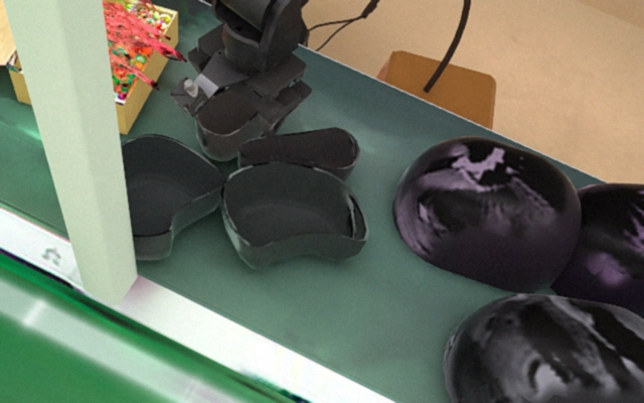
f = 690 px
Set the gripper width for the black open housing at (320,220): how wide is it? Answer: Roughly 4.0 in.
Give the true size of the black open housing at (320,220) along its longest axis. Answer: It comes to about 5.9 in.
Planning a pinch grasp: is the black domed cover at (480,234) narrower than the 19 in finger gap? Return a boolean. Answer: true
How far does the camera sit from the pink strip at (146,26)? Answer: Close to 32.3 in.
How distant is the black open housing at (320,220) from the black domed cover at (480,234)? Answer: I get 7.1 in.
